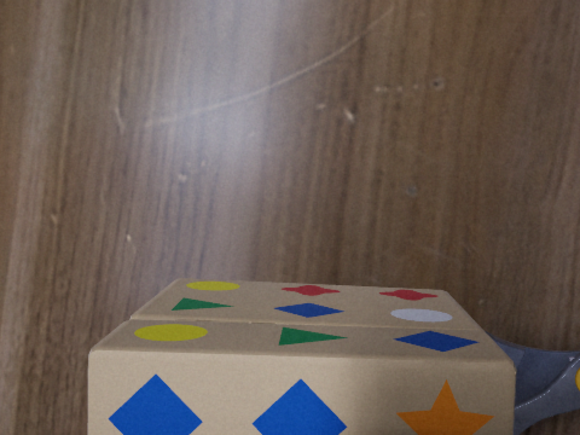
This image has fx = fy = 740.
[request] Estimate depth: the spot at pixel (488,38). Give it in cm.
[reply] Depth: 30.1 centimetres.
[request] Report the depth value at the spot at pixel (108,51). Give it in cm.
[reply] It's about 30.8 centimetres away.
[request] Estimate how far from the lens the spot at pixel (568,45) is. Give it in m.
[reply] About 0.300 metres.
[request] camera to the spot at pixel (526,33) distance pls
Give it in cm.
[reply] Approximately 30.1 centimetres.
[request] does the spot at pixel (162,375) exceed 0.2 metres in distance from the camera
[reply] no
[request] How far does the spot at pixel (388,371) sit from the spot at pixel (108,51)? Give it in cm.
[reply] They're about 24.8 centimetres apart.
